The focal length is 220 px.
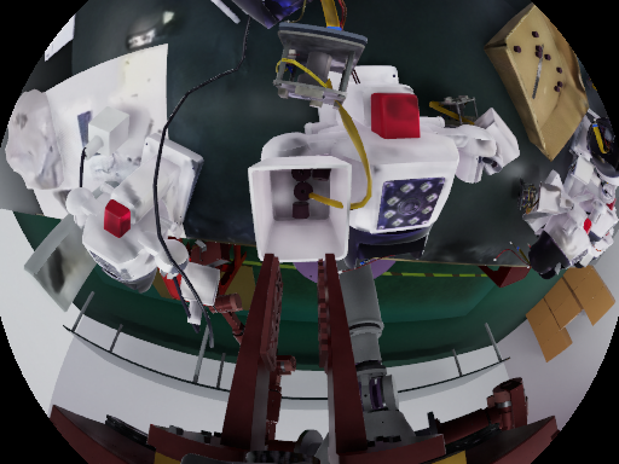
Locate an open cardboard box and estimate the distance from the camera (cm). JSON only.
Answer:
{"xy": [541, 137], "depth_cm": 20.5}

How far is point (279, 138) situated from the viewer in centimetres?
15.4

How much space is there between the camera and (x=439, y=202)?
0.145 metres

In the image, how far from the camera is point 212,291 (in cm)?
27.7

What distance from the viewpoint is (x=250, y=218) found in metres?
0.373

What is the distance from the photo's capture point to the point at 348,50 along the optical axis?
85 millimetres

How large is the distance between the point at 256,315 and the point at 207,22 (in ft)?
1.112

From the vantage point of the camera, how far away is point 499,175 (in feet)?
1.005

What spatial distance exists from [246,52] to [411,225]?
0.280 m

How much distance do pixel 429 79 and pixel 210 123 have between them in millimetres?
316

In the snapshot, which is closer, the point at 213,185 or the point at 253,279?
the point at 213,185

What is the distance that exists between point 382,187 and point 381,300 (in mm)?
1950

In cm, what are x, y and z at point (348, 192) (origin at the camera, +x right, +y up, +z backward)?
(2.0, 2.0, -10.9)

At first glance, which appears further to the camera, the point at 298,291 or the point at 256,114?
the point at 298,291

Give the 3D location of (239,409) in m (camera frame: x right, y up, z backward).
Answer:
(-0.019, -0.048, -0.044)

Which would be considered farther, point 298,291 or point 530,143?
point 298,291

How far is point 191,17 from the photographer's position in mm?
162

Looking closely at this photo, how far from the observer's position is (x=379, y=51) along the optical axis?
0.207 meters
